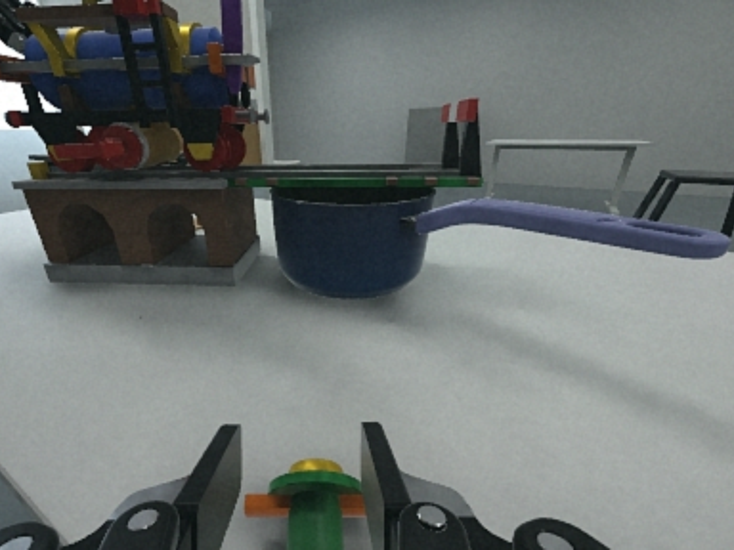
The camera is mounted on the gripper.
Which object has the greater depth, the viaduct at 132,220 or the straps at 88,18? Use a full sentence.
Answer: Of the viaduct at 132,220 and the straps at 88,18, the more distant from the viewpoint is the viaduct.
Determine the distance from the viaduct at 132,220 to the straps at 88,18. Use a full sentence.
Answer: The 3D distance between the viaduct at 132,220 and the straps at 88,18 comes to 0.16 m.
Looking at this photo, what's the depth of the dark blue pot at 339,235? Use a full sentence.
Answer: The dark blue pot at 339,235 has a depth from the camera of 0.28 m.
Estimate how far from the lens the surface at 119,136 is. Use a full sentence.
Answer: The distance from the camera to the surface at 119,136 is 0.26 m.
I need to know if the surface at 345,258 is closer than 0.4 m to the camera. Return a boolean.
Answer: true
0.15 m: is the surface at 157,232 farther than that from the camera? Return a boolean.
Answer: true
